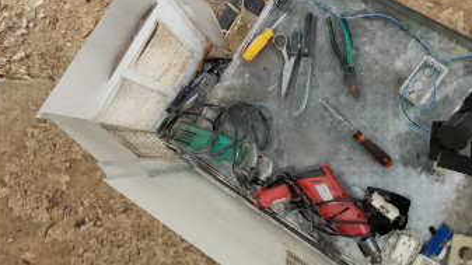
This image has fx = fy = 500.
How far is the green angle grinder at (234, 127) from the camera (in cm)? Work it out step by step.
Physical span ~ 17.2 cm
Endpoints: (213, 159), (250, 103)
Apparent span = sqrt((250 - 213)**2 + (159 - 103)**2) = 67 px
Distance = focal length * physical span / apparent span = 500 * 17.2 / 67 = 128.4 cm
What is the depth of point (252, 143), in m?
1.195
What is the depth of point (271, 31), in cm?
128.4
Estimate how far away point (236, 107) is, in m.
1.262
